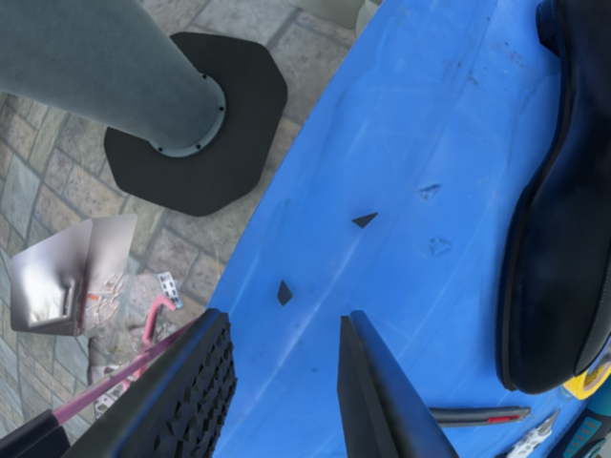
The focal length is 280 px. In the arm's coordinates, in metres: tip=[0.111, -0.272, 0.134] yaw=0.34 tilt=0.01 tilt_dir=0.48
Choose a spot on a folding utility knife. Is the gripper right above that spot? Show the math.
Folding utility knife: at (528, 444)
Spot straight below the gripper: (292, 290)
Offset right in the picture: about 0.199 m
Offset up in the picture: about -0.158 m
Picture right, in the arm's axes = (cos(yaw), sin(yaw)) = (cos(0.34), sin(0.34)) = (0.943, 0.333)
Picture up, in the arm's axes = (-sin(yaw), cos(yaw)) = (-0.333, 0.943)
Move = offset right * picture right + offset up * picture up = 0.199 * (0.943, 0.333) + (-0.158) * (-0.333, 0.943) = (0.240, -0.083) m
New position = tip + move = (0.111, -0.272) + (0.240, -0.083) = (0.351, -0.355) m
Length of the move = sqrt(0.240^2 + (-0.083)^2) = 0.254 m
Lined up (within 0.02 m)? 0.254 >= 0.02, so no
